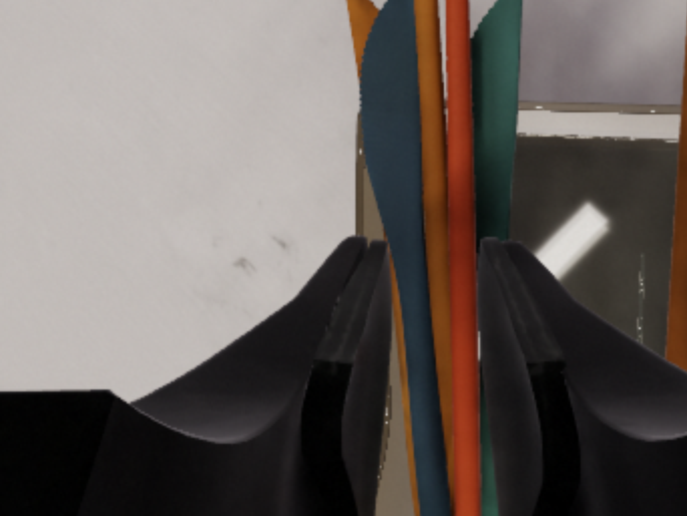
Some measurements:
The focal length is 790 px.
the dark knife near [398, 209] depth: 18 cm
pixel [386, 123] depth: 17 cm
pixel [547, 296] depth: 11 cm
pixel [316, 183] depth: 26 cm
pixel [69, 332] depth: 31 cm
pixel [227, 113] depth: 27 cm
